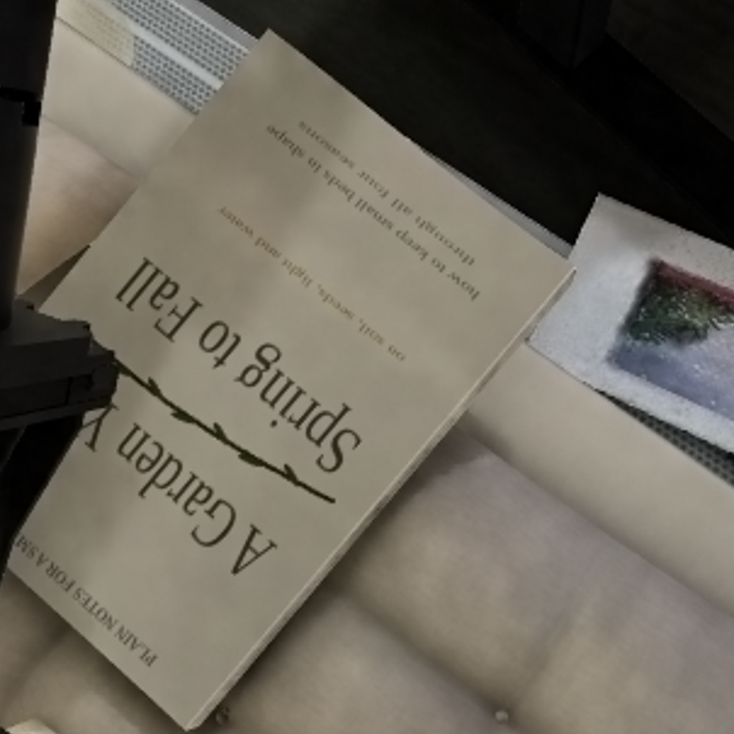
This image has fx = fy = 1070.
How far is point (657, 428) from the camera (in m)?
0.624
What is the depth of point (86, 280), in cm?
38.2
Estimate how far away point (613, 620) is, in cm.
36.8
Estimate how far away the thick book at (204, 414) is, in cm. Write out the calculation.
Physical size: about 20.4 cm
Opposite edges: (48, 602), (422, 153)
Apparent size = sqrt((422 - 48)^2 + (602 - 153)^2) = 584 px
Depth = focal length * physical size / apparent size = 1070 * 20.4 / 584 = 37.4 cm
